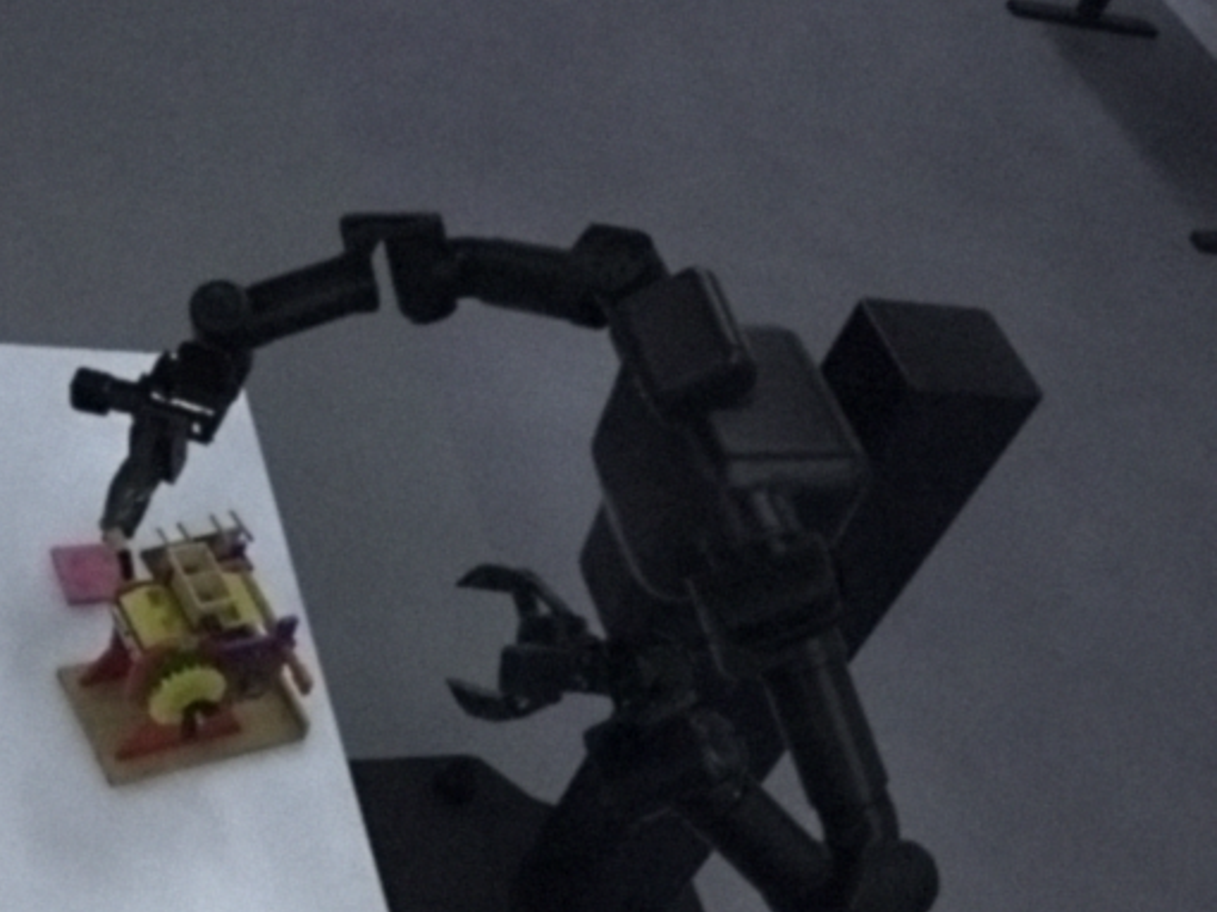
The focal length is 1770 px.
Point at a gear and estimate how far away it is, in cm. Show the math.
Position in the image: (175, 703)
Edge pixels: (150, 713), (217, 673)
Size in pixels = √((217 − 150)² + (713 − 673)²) = 78 px
Real size ≈ 8.3 cm
Depth = focal length × real size / size in pixels = 1770 × 8.3 / 78 = 188.3 cm
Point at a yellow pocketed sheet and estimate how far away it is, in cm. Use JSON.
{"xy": [146, 605], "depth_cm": 193.4}
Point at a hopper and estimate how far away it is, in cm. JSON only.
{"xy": [192, 590], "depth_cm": 189.9}
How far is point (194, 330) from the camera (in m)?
2.135
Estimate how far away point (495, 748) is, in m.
3.273
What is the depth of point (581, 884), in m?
2.488
